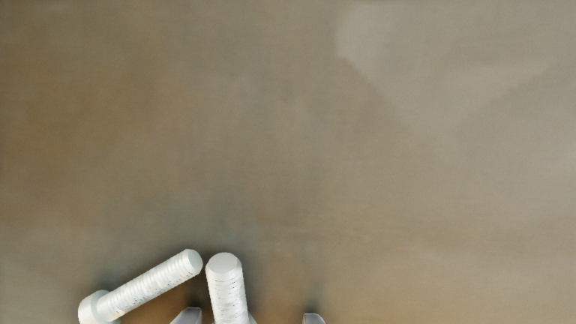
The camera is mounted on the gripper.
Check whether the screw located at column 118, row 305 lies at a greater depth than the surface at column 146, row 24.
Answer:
yes
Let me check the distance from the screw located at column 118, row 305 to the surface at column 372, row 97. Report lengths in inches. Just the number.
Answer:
2
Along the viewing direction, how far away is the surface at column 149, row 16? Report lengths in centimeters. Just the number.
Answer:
7
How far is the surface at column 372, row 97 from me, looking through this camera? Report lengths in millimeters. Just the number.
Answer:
73
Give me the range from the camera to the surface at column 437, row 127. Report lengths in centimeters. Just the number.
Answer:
8
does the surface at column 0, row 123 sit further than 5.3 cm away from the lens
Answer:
yes
